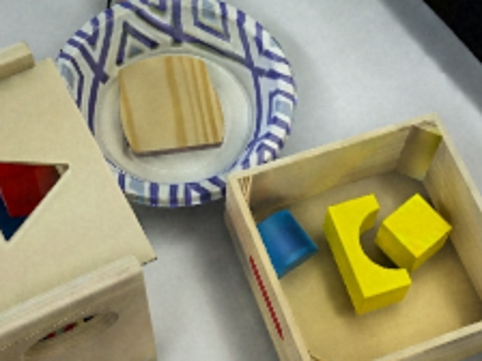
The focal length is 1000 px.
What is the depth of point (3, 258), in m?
0.463
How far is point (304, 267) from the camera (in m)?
0.606
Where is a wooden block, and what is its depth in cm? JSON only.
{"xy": [168, 95], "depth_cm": 64.5}
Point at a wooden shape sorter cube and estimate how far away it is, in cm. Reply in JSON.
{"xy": [76, 269], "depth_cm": 46.3}
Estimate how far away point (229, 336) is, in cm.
58.8
